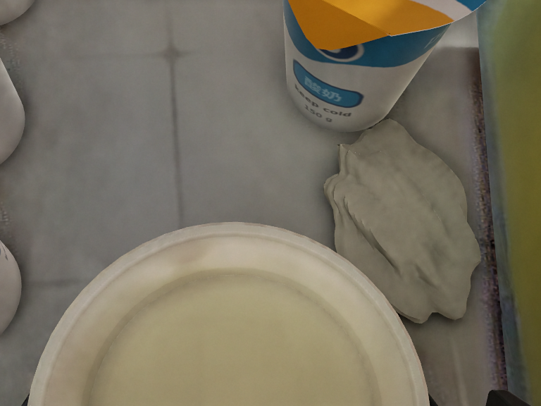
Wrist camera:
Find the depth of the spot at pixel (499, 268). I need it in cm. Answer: That's 22.5 cm.
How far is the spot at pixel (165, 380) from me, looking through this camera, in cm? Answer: 12.8 cm from the camera.
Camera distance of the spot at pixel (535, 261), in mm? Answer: I'd say 198 mm.
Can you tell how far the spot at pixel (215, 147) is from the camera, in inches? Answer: Maybe 10.1 in.
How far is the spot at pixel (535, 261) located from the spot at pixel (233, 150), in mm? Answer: I'd say 124 mm.
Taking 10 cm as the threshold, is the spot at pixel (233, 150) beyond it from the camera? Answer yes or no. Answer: Yes
